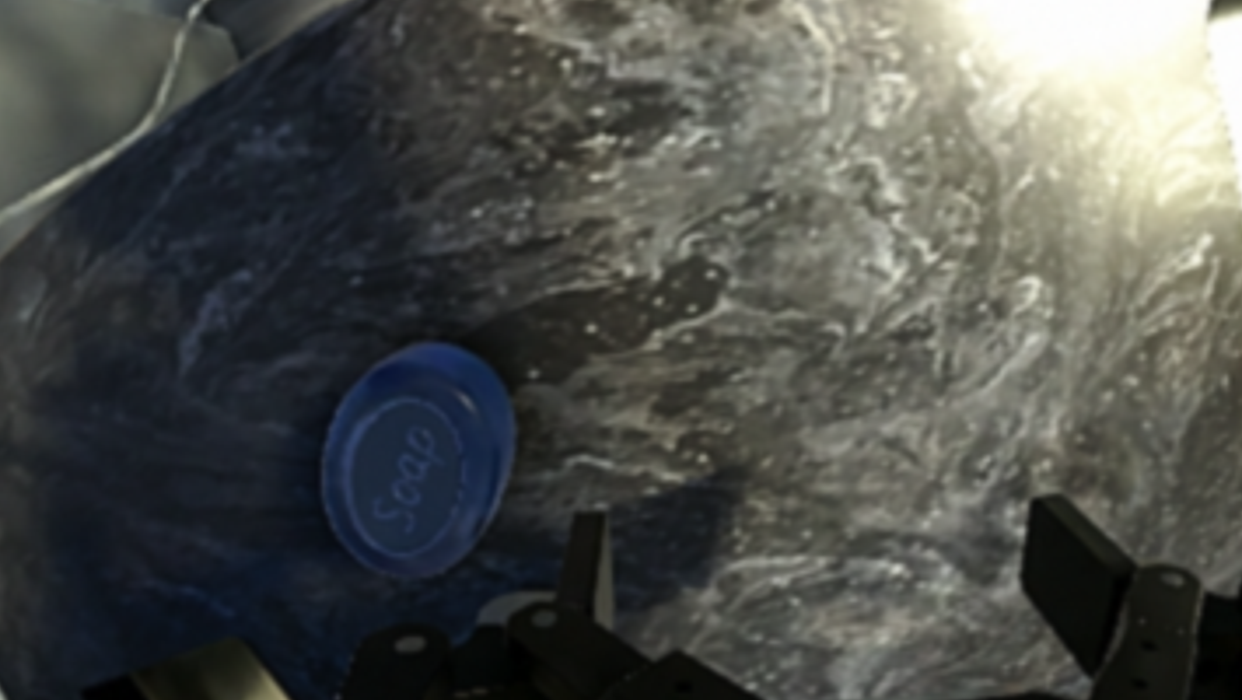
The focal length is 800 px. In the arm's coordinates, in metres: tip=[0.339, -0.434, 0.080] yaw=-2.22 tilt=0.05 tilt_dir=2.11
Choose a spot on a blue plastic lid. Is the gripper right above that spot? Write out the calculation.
Blue plastic lid: at (400, 498)
Where the gripper would land: (769, 391)
Offset right in the picture ≈ -0.114 m
Offset up in the picture ≈ -0.024 m
Picture right, in the arm's axes = (cos(yaw), sin(yaw)) = (cos(-2.22), sin(-2.22)) = (-0.605, -0.797)
Picture up, in the arm's axes = (-sin(yaw), cos(yaw)) = (0.797, -0.605)
Move = offset right × picture right + offset up × picture up = -0.114 × (-0.605, -0.797) + (-0.024) × (0.797, -0.605) = (0.050, 0.105) m
Target = tip + move = (0.339, -0.434) + (0.050, 0.105) = (0.389, -0.329) m
Distance to move = √(0.050² + 0.105²) = 0.116 m
Lined up (within 0.02 m)? 0.116 ≥ 0.02, so no
